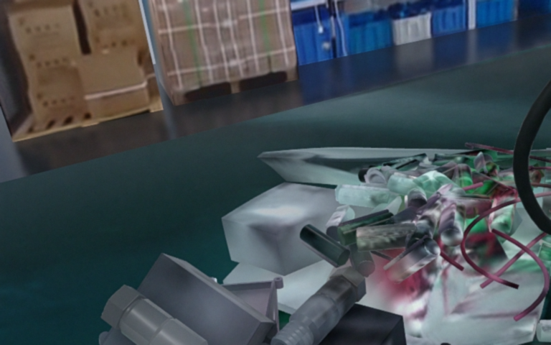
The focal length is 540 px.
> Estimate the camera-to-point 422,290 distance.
0.467 metres.
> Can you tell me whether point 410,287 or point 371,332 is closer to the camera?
Point 371,332.
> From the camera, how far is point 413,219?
0.461 metres.
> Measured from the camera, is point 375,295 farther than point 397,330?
Yes.
